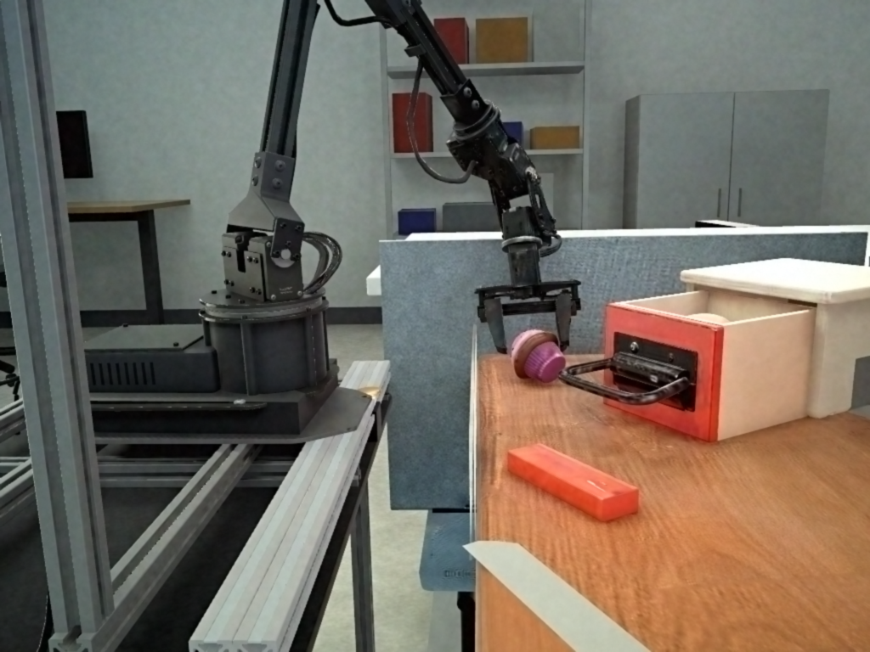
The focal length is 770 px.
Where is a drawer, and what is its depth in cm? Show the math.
Pixel: (713, 386)
Endpoints: (604, 348), (809, 382)
Apparent span = √((809 - 604)² + (382 - 348)²) = 208 px
Real span ≈ 15.8 cm
Distance = focal length × real span / apparent span = 770 × 15.8 / 208 = 58.5 cm
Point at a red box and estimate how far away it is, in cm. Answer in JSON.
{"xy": [585, 491], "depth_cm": 44.6}
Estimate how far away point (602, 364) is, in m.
0.616
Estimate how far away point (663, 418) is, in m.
0.593
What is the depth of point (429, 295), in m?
0.836
